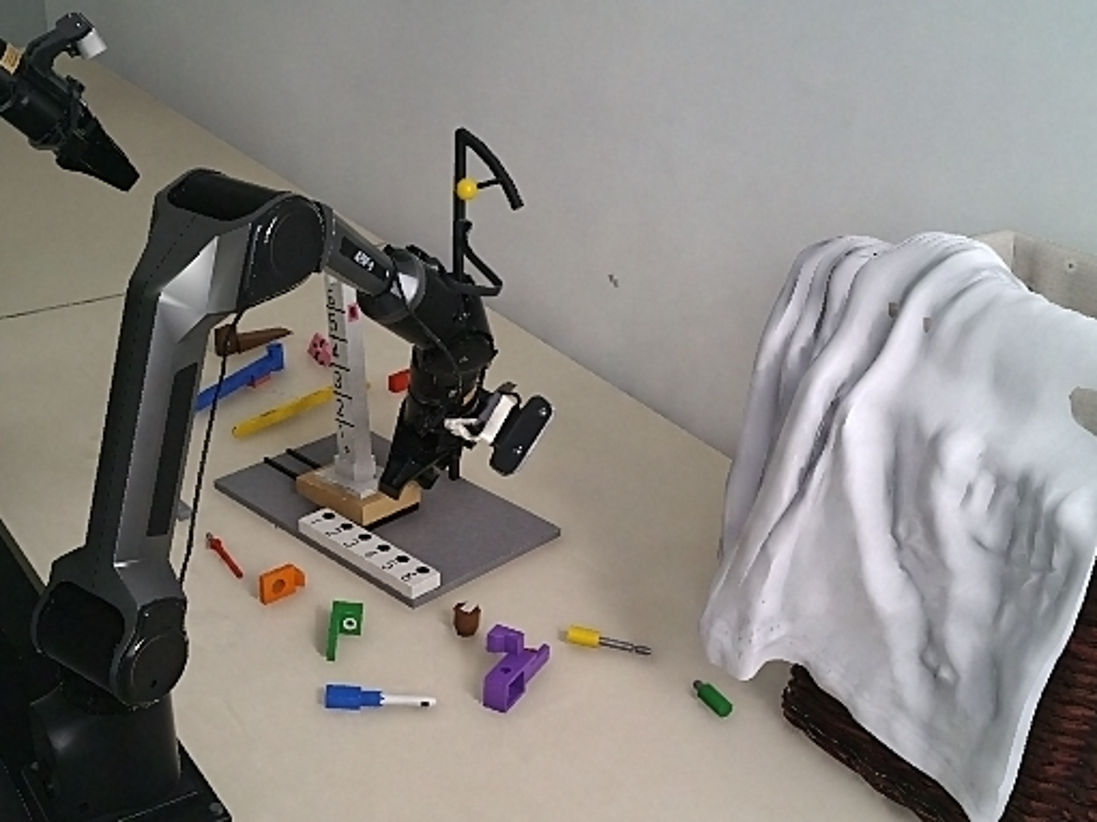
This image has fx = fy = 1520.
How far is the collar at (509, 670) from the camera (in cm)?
123.9
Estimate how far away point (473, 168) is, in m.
1.90
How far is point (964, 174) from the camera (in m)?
1.24
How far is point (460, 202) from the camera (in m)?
1.38
